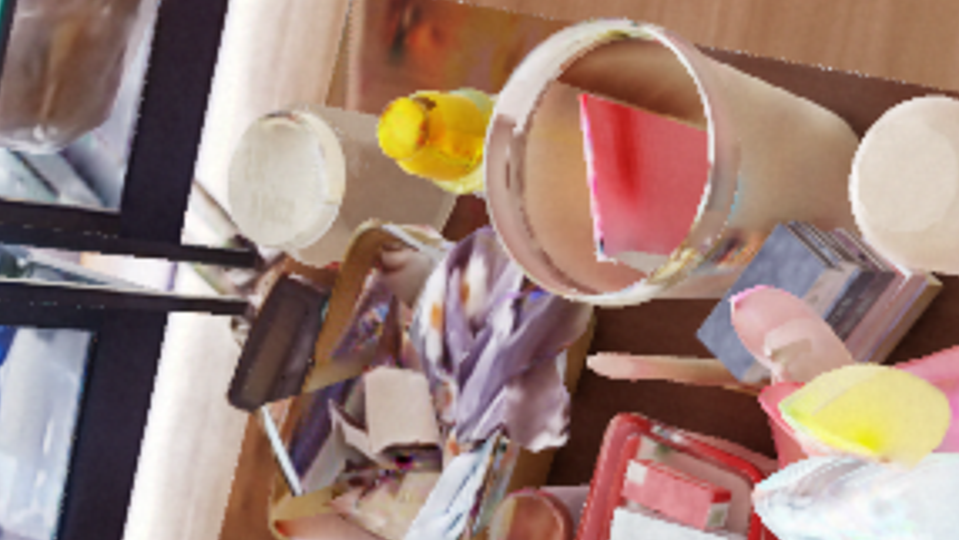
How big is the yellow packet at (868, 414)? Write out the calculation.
Real span ≈ 8.0 cm
Edge pixels: (787, 399), (945, 429)
Span in pixels = √((945 - 787)² + (429 - 399)²) = 161 px
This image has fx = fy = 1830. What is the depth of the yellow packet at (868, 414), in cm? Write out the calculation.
Distance from the camera = focal length · real span / span in pixels = 1830 · 8.0 / 161 = 90.9 cm
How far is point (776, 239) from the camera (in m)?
1.08
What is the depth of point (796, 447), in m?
1.09
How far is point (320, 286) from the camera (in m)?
1.45
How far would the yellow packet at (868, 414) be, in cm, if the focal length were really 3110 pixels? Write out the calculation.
Distance from the camera = focal length · real span / span in pixels = 3110 · 8.0 / 161 = 154.5 cm
